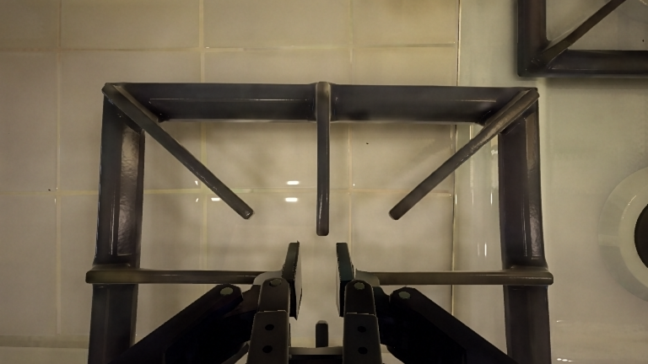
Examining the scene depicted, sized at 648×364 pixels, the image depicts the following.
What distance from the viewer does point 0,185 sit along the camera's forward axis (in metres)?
0.24

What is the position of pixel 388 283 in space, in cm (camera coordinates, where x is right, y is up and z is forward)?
(3.3, -5.2, 16.1)

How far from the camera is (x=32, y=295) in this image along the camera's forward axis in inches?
9.35

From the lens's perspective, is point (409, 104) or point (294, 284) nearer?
point (294, 284)

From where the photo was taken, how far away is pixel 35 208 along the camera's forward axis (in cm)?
23.8

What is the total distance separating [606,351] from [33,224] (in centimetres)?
44.6

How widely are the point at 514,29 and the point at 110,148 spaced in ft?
0.97

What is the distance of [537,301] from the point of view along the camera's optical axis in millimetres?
181

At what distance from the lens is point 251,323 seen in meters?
0.13

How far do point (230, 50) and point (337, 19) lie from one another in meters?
0.08

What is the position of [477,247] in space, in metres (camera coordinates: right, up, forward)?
(0.117, -0.050, 0.238)

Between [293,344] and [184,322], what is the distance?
14.4 cm

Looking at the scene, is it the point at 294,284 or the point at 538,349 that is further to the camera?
the point at 538,349

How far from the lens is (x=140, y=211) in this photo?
19.2 centimetres

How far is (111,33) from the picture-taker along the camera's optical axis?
0.24 meters

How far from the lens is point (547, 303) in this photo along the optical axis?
18.1 centimetres
